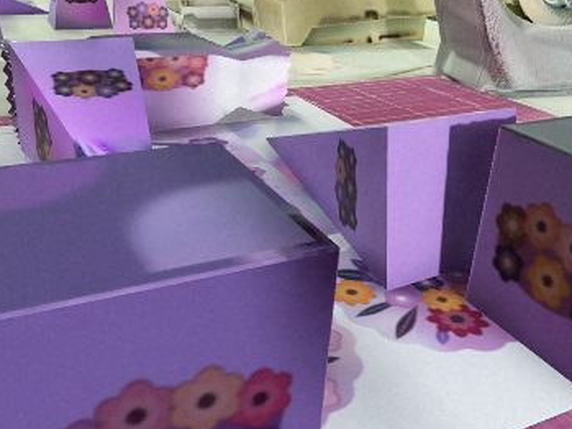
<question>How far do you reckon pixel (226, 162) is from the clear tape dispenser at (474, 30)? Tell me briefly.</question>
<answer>Straight line: 39.8 centimeters.</answer>
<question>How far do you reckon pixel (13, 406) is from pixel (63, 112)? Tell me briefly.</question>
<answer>Straight line: 19.0 centimeters.</answer>
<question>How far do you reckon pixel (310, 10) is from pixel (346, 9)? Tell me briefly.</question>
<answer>Straight line: 3.8 centimeters.</answer>
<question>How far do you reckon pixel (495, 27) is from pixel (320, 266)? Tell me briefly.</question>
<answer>Straight line: 42.2 centimeters.</answer>
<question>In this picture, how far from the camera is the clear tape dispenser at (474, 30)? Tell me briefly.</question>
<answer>About 48.7 centimeters.</answer>
